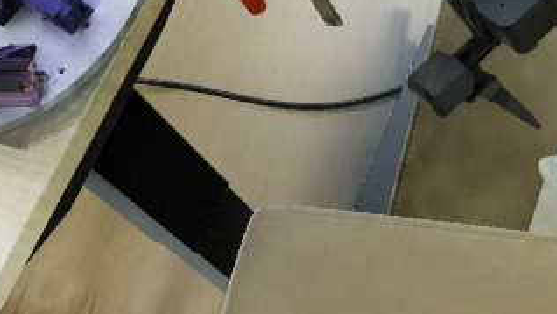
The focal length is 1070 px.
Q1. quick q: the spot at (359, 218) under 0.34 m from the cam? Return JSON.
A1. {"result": false}

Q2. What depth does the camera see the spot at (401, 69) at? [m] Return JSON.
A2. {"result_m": 1.600}

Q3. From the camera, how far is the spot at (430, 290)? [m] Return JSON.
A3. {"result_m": 0.659}

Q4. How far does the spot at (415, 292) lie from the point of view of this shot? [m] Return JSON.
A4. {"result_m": 0.662}

